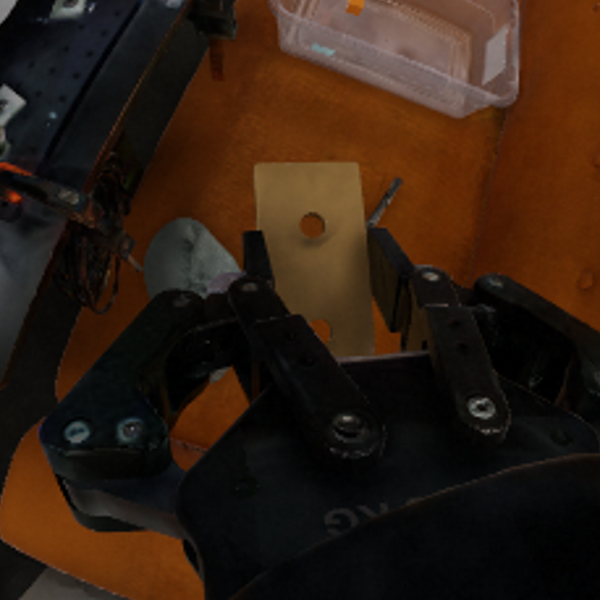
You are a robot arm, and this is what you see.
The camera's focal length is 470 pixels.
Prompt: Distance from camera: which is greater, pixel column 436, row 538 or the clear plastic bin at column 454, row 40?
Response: the clear plastic bin at column 454, row 40

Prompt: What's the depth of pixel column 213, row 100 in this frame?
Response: 0.691 metres

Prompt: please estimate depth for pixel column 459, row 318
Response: 0.105 metres

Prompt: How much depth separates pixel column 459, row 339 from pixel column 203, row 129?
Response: 0.585 metres

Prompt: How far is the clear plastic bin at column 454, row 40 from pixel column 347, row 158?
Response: 0.352 metres

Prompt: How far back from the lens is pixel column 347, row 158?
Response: 0.704 metres

